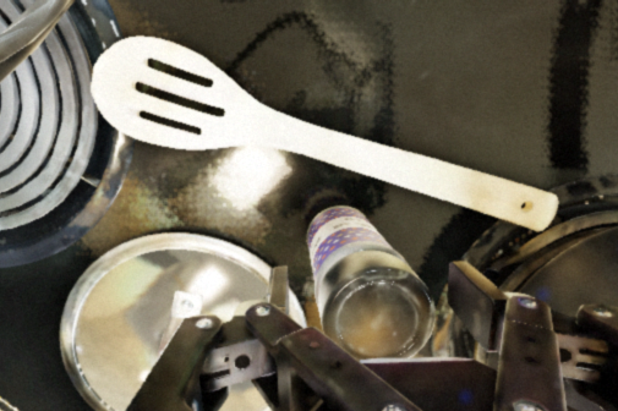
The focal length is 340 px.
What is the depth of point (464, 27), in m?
0.21
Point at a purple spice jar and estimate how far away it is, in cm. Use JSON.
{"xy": [342, 229], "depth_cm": 17.9}
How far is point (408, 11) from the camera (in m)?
0.20
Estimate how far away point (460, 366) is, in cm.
8.9
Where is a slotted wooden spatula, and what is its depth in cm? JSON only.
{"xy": [437, 174], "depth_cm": 22.1}
